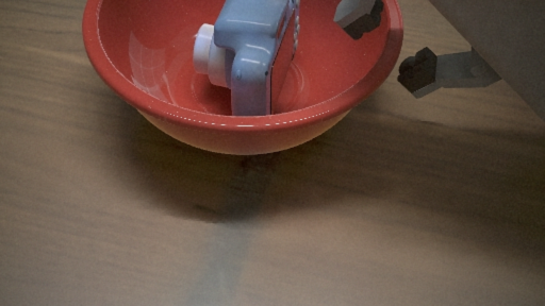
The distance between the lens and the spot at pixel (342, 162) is 13.5 inches.
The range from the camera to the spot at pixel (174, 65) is 14.9 inches.
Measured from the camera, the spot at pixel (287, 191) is 12.9 inches away.
